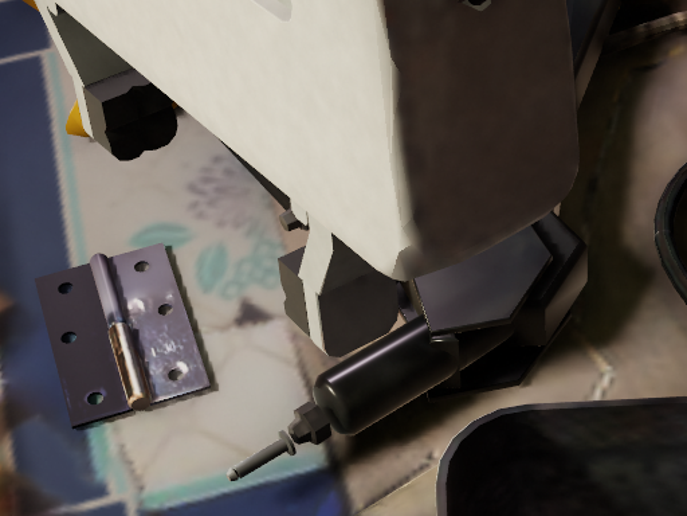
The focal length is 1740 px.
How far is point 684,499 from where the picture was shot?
0.38 metres

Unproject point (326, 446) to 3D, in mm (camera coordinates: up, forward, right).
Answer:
(-55, 503, -5)

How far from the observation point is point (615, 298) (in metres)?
0.53

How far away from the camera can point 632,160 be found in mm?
574

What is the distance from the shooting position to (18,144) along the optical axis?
60.6 centimetres

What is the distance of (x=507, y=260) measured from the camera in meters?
0.51

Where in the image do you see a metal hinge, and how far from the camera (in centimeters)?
[108,363], 52.9 centimeters

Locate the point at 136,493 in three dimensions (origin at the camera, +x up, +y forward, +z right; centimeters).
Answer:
(-6.7, 49.8, -5.9)

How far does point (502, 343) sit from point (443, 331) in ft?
0.09

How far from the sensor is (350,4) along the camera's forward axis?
25.0 cm

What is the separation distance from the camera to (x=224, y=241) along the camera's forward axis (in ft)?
1.85

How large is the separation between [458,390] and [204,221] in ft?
0.37

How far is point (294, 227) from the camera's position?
548 millimetres

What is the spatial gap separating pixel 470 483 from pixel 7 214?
10.25 inches

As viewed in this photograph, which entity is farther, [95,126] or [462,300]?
[462,300]

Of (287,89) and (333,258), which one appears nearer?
(287,89)

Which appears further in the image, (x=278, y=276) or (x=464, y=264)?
(x=278, y=276)

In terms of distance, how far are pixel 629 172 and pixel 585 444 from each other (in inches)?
8.36
